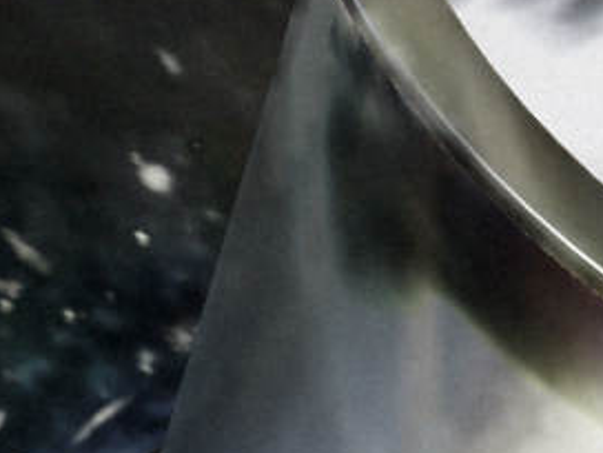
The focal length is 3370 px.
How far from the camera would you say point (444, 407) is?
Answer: That's 38.4 centimetres.
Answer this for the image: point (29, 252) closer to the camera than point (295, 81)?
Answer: No
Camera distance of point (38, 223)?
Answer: 59.6 centimetres from the camera.
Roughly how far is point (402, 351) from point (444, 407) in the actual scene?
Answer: Roughly 0.9 centimetres in a straight line.
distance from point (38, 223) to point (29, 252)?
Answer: It comes to 0.8 centimetres.
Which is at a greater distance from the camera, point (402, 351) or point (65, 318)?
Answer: Point (65, 318) is the farther one.
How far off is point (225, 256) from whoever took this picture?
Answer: Somewhere near 45.4 centimetres.
